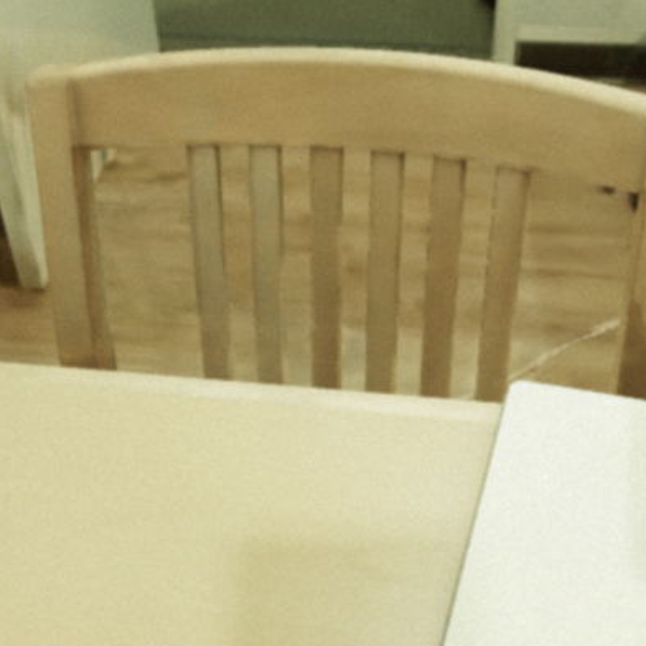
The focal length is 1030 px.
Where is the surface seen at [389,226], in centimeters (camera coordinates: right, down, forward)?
(5.0, -7.3, 77.2)

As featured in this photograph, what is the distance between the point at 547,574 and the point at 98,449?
25.4cm

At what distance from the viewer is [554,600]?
0.492 metres

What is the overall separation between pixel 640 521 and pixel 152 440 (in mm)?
266

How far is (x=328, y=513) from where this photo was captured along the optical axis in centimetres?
54.9

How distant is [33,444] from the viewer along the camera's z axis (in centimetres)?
59.3

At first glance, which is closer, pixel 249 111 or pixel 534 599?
pixel 534 599

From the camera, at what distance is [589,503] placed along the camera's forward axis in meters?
0.532

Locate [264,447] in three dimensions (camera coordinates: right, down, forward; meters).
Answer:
(-0.033, 0.069, 0.585)

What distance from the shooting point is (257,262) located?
807mm

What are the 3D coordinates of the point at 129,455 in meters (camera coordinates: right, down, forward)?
(-0.108, 0.074, 0.584)

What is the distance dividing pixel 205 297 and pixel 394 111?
222 mm

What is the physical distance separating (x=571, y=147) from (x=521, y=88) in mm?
53

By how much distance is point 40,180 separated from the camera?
75.9 cm

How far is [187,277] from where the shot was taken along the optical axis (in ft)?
6.360

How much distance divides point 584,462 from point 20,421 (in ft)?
1.049

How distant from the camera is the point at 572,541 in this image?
20.30 inches

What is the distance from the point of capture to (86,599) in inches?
20.26

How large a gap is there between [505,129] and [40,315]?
4.373ft
